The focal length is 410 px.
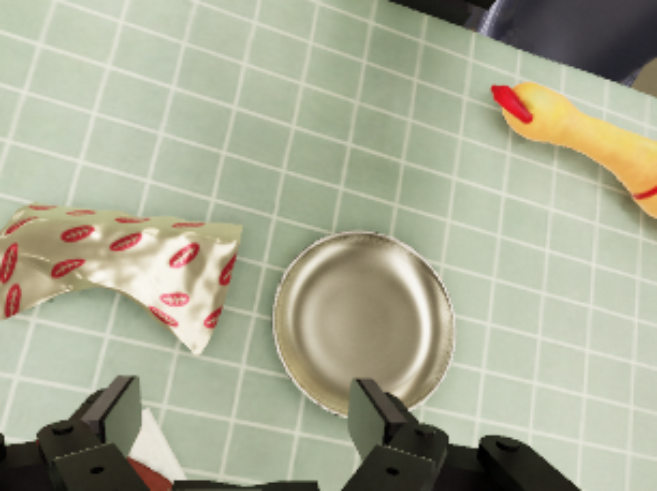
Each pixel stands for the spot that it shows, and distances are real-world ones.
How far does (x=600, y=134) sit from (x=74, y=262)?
414 mm

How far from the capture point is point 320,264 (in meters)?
0.316

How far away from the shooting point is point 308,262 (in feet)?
1.014

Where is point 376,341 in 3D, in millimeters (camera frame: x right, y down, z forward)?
(33, 76, 311)

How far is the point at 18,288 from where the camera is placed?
0.230 metres

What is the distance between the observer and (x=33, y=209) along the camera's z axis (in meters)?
0.251

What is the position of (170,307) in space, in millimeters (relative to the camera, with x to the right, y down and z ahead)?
(-105, 42, 254)

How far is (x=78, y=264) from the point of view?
23.7 centimetres

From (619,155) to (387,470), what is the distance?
409 mm

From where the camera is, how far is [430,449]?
3.79 inches

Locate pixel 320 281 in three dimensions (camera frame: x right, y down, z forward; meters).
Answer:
(-0.009, 0.031, 0.312)

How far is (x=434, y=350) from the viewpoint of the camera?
1.047 feet

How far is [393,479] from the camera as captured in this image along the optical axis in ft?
0.242

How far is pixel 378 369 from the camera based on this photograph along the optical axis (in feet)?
0.995
